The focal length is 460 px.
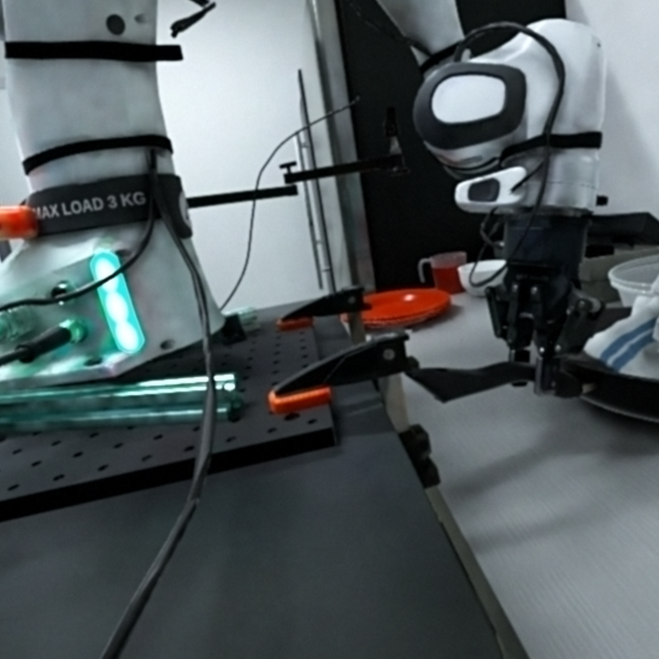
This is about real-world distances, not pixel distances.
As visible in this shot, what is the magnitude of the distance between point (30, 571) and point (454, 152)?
440mm

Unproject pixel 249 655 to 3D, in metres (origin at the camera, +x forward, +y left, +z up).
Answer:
(0.175, 0.026, -0.108)

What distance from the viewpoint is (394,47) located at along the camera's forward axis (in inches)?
45.84

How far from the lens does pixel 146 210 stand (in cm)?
35.4

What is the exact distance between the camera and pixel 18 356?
0.949 ft

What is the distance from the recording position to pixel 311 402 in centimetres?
31.8

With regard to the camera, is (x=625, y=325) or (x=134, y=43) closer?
(x=134, y=43)

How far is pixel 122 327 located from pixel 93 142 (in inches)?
5.41

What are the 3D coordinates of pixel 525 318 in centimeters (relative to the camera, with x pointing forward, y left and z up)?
(46.0, -20.3, 1.7)

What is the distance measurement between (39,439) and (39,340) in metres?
0.087

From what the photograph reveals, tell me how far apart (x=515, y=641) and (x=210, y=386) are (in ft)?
0.837

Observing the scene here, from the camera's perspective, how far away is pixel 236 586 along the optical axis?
20.5 centimetres

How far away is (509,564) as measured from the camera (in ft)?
1.185

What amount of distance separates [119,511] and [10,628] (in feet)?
0.222

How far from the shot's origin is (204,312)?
30.7 cm

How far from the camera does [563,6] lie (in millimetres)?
1166

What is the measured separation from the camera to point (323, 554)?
0.693 feet

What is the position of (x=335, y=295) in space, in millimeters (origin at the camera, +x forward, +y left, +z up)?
(511, -9, 45)

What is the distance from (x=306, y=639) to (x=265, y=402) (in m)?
0.177
